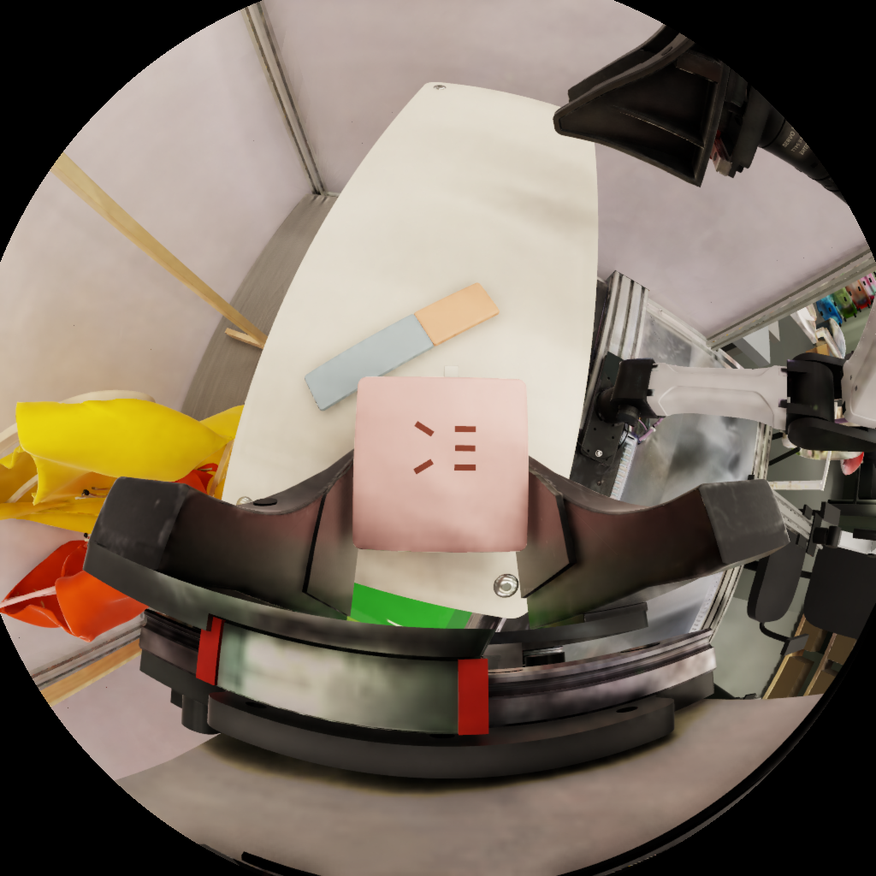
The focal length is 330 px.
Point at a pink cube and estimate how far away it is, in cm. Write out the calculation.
Position in the image: (417, 494)
Edge pixels: (440, 376), (440, 552)
Size in the image = 552 - 376 = 176 px
Actual size ≈ 5.9 cm
Depth = focal length × actual size / size in the image = 330 × 5.9 / 176 = 11.1 cm
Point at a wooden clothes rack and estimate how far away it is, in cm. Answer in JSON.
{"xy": [254, 337], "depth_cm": 44.7}
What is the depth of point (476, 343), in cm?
18.1
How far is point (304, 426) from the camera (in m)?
0.175
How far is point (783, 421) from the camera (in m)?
0.212
